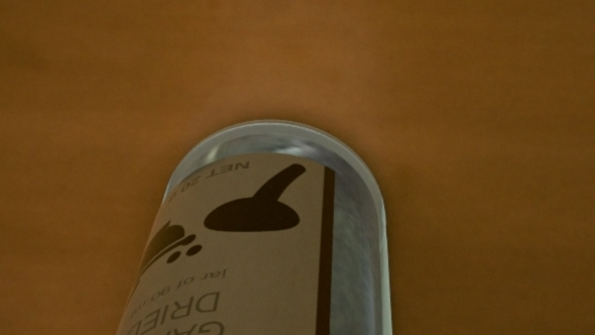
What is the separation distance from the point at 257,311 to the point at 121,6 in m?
0.066

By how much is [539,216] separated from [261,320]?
79 millimetres

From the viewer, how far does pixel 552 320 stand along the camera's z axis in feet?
0.610

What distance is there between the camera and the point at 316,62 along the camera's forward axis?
16.1 centimetres

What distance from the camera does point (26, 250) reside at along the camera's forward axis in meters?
0.184

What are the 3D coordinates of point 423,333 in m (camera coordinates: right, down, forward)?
(0.026, 0.035, 0.189)

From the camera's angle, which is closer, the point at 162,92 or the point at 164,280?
the point at 164,280

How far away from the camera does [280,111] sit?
16.6cm

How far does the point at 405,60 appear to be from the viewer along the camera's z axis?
0.159 metres

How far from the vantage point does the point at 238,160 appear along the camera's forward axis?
15.1 centimetres

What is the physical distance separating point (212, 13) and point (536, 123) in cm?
6.1

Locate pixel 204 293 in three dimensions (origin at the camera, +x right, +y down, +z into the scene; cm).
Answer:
(-1.2, 1.7, 12.0)

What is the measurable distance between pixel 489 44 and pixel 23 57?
0.267 feet

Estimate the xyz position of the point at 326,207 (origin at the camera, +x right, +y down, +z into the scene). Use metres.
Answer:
(0.004, 0.006, 0.142)

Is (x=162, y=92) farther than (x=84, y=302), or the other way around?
(x=84, y=302)

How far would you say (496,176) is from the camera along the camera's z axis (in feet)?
0.557

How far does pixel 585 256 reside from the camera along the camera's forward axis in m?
0.178

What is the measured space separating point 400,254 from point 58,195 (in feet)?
0.221

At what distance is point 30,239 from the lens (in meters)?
0.182

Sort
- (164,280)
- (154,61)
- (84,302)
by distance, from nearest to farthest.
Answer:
(164,280)
(154,61)
(84,302)

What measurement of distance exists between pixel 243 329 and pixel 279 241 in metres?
0.020

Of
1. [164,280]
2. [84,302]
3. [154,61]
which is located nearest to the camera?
[164,280]
